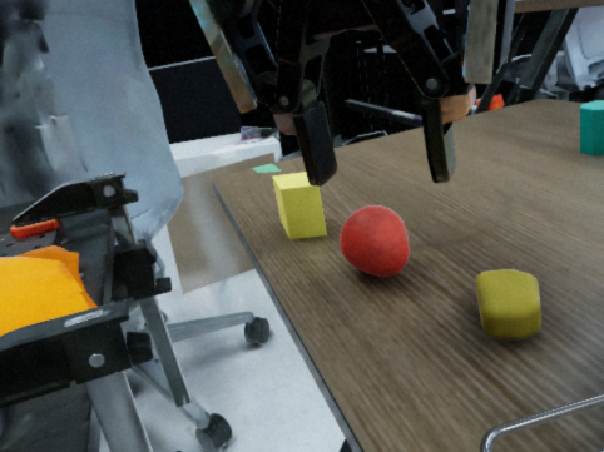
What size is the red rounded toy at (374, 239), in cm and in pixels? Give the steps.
Real size ≈ 4.1 cm
Edges: (374, 205), (374, 275)
Size in the image = 275 - 205 = 70 px
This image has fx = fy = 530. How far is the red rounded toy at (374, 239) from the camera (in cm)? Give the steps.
Depth = focal length * real size / size in the image = 530 * 4.1 / 70 = 31.0 cm
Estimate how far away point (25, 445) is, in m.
0.226
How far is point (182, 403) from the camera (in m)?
0.548
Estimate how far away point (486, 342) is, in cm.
24.6
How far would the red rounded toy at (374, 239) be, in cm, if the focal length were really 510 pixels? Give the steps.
Depth = focal length * real size / size in the image = 510 * 4.1 / 70 = 29.9 cm
